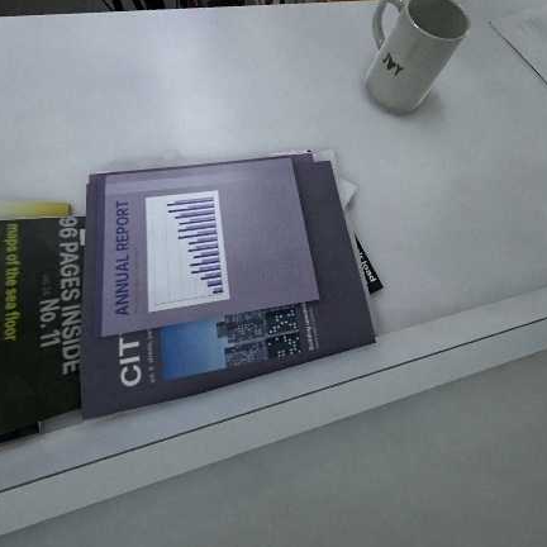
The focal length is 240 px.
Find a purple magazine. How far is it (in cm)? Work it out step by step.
Position in the image: (199, 266)
Edge pixels: (82, 300), (350, 240)
Span in pixels = √((350 - 82)² + (300 - 240)²) = 275 px
Real span ≈ 29.4 cm
Depth = focal length · real span / span in pixels = 240 · 29.4 / 275 = 25.7 cm
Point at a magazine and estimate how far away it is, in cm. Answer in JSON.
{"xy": [141, 166], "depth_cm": 29.2}
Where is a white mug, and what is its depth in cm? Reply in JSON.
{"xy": [400, 61], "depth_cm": 32.0}
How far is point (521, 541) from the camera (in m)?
0.072
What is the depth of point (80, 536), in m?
0.117
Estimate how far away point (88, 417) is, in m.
0.218
